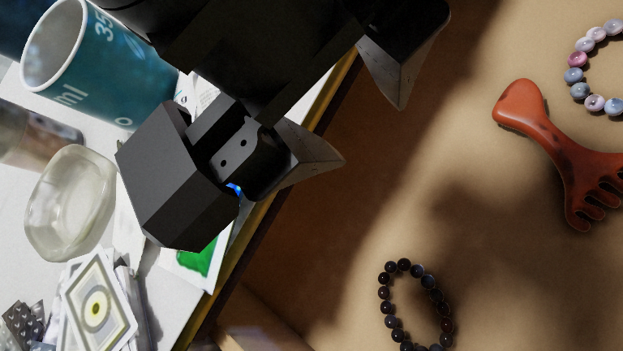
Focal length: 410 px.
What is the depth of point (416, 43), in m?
0.159
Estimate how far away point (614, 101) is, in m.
0.300
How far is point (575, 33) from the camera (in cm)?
34.2
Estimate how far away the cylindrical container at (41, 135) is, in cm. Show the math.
Physical size ~ 5.4 cm
Edges: (34, 172), (55, 119)
Size in pixels = sqrt((55 - 34)**2 + (172 - 119)**2) = 57 px
Depth = focal length * physical size / size in pixels = 410 * 5.4 / 57 = 38.8 cm
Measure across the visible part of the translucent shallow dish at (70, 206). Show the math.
Physical size ~ 10.0 cm
Edges: (44, 259), (97, 152)
Size in pixels = sqrt((97 - 44)**2 + (259 - 152)**2) = 119 px
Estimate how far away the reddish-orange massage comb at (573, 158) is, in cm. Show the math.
Physical size ~ 12.0 cm
Edges: (516, 79), (609, 207)
Size in pixels = sqrt((609 - 516)**2 + (207 - 79)**2) = 158 px
Depth = focal length * physical size / size in pixels = 410 * 12.0 / 158 = 31.1 cm
